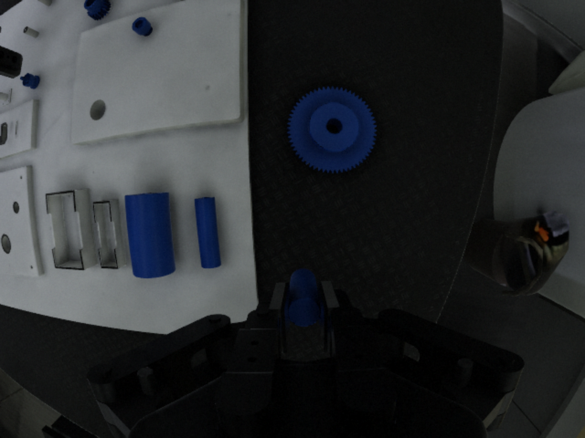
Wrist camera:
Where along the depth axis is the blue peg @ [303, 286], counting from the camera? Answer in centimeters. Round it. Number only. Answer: 15
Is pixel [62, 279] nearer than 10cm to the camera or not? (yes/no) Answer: no
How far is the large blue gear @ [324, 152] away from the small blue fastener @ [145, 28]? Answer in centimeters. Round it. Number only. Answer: 16
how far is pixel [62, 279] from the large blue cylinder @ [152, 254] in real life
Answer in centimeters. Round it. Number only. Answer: 14
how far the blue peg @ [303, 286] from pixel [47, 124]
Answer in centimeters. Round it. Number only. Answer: 27
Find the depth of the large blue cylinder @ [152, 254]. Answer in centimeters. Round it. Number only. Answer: 18
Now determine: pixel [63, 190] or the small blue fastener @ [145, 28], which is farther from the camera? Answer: pixel [63, 190]
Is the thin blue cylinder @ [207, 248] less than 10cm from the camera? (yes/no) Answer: no
